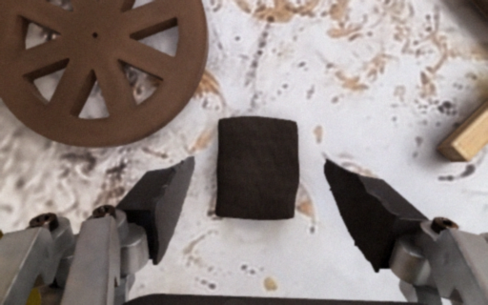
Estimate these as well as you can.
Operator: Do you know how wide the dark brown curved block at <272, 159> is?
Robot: Something like 4.5 cm.
